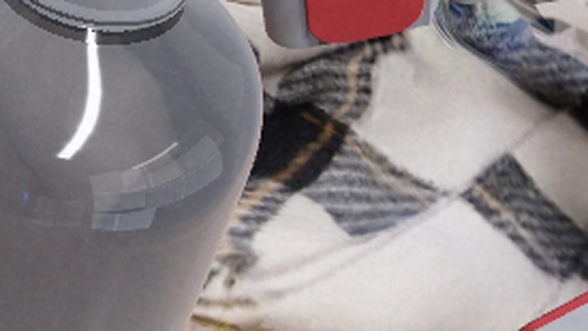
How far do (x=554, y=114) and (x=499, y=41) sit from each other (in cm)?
6.2

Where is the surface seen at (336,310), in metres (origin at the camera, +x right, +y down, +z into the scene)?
(0.013, 0.044, 0.279)

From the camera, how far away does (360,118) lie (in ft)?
1.103

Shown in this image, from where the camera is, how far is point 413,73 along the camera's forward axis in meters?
0.355

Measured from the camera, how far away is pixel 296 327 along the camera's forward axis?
0.905ft

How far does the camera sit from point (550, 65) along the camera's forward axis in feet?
1.372

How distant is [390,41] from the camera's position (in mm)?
360

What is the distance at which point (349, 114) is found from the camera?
335 mm

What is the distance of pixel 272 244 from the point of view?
0.942 feet

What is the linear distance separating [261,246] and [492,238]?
0.088 meters

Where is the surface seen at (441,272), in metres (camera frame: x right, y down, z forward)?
(0.049, 0.035, 0.301)

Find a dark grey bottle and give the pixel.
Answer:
[35,197]

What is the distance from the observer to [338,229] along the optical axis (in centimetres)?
31.1
